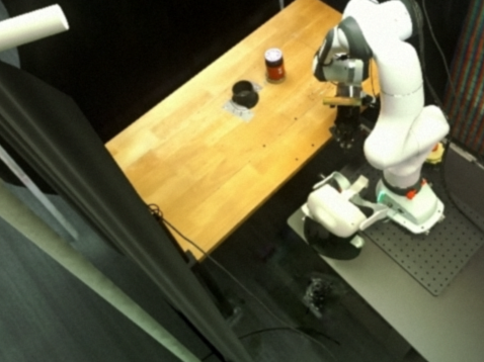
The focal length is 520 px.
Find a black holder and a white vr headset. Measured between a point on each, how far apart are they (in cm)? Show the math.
Black holder: pixel (237, 92), depth: about 200.9 cm
White vr headset: pixel (340, 217), depth: about 147.8 cm
Gap across the image: about 51.6 cm
Depth gap = 200.9 - 147.8 = 53.1 cm
Total distance = sqrt(gap across the image^2 + depth gap^2) = sqrt(51.6^2 + 53.1^2) = 74.0 cm
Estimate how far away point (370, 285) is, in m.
1.587
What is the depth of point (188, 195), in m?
1.780
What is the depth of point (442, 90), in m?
2.391
